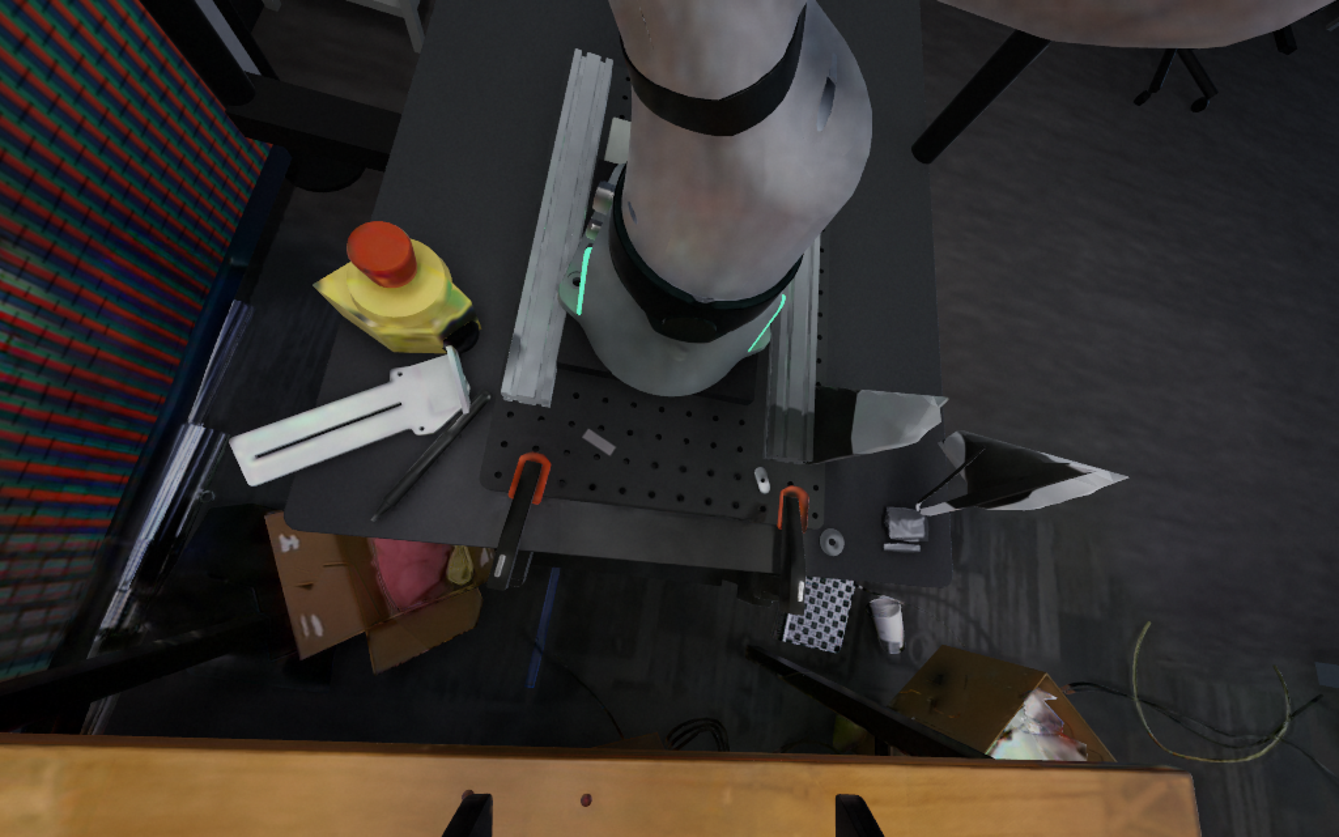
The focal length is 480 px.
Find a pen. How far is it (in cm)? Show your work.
Position in the image: (440, 447)
Edges: (372, 520), (488, 391)
Apparent span = sqrt((488 - 372)^2 + (520 - 391)^2) = 173 px
Physical span: about 13.0 cm
Depth = focal length * physical span / apparent span = 480 * 13.0 / 173 = 36.1 cm
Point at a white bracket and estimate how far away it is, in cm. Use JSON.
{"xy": [440, 379], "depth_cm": 39.9}
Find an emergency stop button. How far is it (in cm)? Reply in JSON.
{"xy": [395, 270], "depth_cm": 32.4}
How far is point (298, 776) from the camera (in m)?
0.307
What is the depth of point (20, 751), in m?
0.282
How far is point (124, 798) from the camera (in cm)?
28.7
